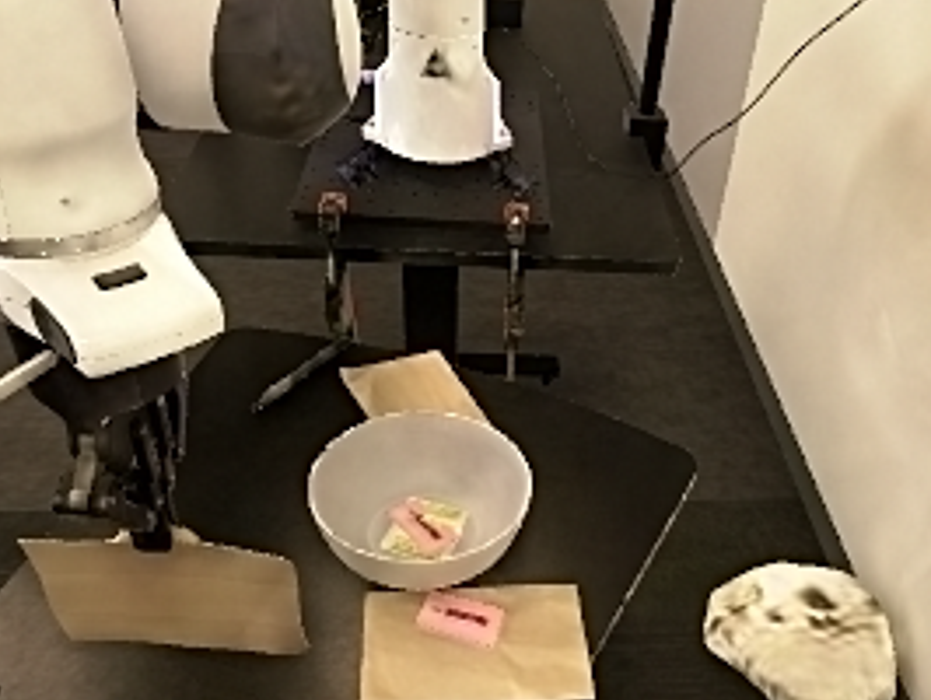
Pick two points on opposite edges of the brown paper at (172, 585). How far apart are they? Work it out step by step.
Actual span ~ 16.2 cm
Opposite edges: (38, 576), (296, 595)
Span in pixels = sqrt((296 - 38)**2 + (595 - 576)**2) = 259 px
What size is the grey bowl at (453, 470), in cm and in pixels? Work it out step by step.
Actual span ~ 16.9 cm
Opposite edges: (308, 502), (527, 502)
Span in pixels = 527 - 308 = 219 px
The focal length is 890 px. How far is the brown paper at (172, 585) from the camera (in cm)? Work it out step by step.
Distance from the camera = focal length * actual span / span in pixels = 890 * 16.2 / 259 = 55.7 cm
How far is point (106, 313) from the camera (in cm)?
37.7
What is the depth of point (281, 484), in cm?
75.8
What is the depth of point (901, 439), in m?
1.754
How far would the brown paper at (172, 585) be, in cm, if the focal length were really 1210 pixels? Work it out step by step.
Distance from the camera = focal length * actual span / span in pixels = 1210 * 16.2 / 259 = 75.7 cm
